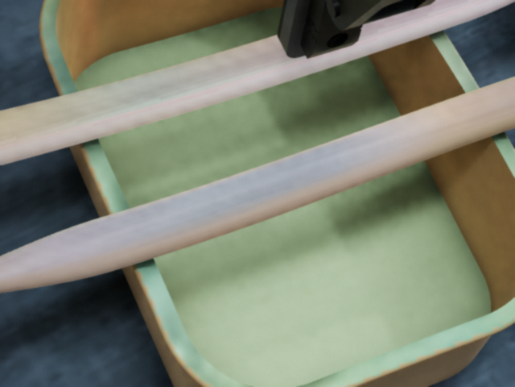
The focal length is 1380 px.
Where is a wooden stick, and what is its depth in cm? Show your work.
Position in the image: (276, 181)
Edges: (251, 168), (269, 219)
Size in pixels = √((269 - 251)² + (219 - 168)²) = 54 px
True size ≈ 1.5 cm
Depth = focal length × true size / size in pixels = 1380 × 1.5 / 54 = 38.3 cm
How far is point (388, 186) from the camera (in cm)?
46.9
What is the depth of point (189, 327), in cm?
43.7
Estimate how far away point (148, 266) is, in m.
0.391
